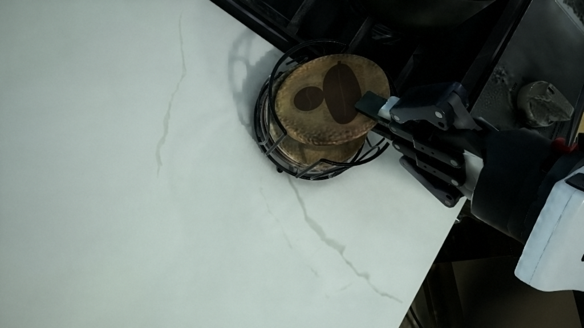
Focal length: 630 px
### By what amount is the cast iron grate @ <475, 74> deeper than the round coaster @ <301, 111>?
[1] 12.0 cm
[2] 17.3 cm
1

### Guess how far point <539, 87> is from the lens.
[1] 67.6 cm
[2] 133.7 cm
1

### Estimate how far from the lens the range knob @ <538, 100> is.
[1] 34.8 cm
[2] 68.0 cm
2

